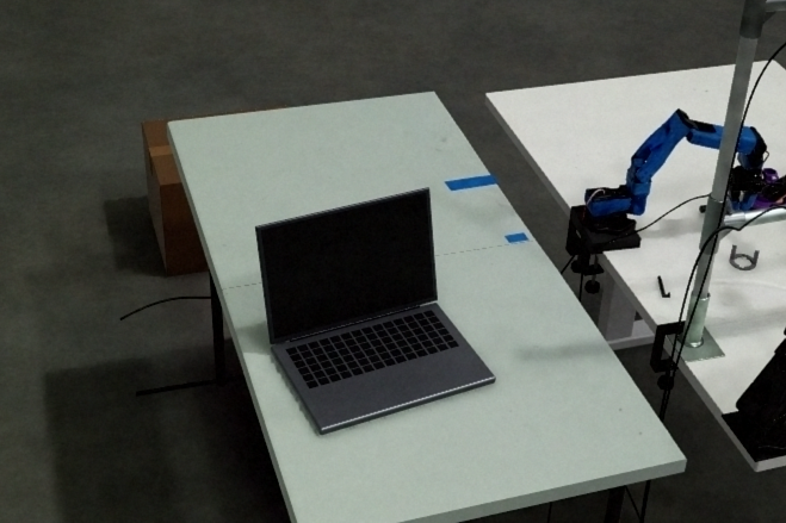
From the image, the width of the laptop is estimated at 0.31 metres.
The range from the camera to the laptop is 2.09 metres.
